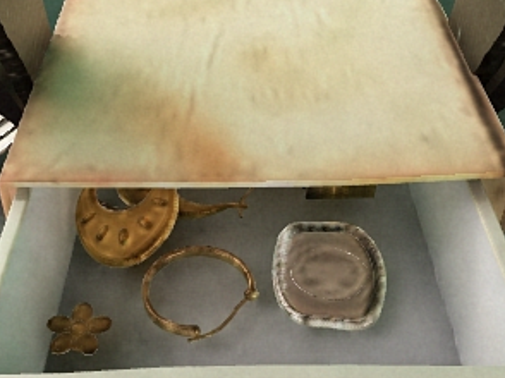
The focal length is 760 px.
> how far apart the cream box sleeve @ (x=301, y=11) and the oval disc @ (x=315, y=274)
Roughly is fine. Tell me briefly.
Close to 2 inches.
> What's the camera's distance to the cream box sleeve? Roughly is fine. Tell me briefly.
Roughly 5 inches.
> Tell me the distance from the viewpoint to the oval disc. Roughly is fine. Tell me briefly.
About 5 inches.
